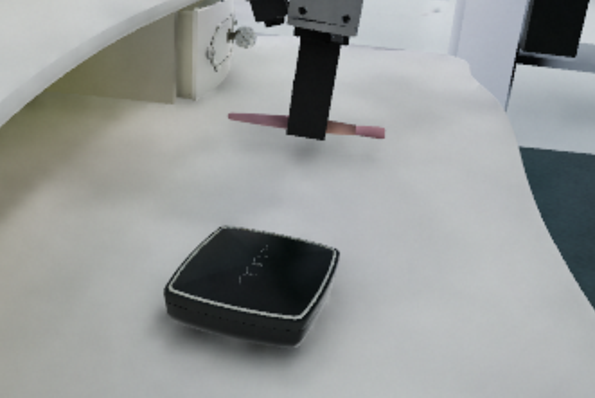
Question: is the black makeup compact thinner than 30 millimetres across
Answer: No

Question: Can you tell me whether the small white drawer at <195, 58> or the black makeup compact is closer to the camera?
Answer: The black makeup compact

